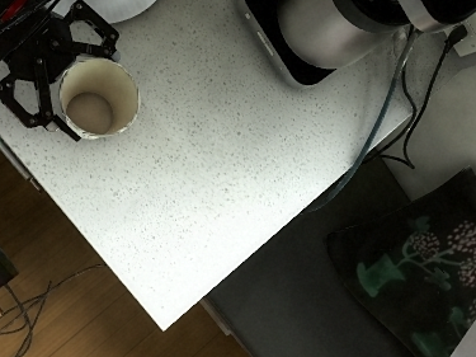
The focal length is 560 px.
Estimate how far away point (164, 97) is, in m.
0.77
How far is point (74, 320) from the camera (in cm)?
162.6
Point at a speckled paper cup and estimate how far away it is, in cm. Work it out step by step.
Location: (103, 104)
Edges: (86, 59), (111, 135)
Apparent span = √((111 - 86)² + (135 - 59)²) = 80 px
Actual span ≈ 9.5 cm
Distance = focal length × actual span / apparent span = 560 × 9.5 / 80 = 66.5 cm
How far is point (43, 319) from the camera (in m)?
1.60
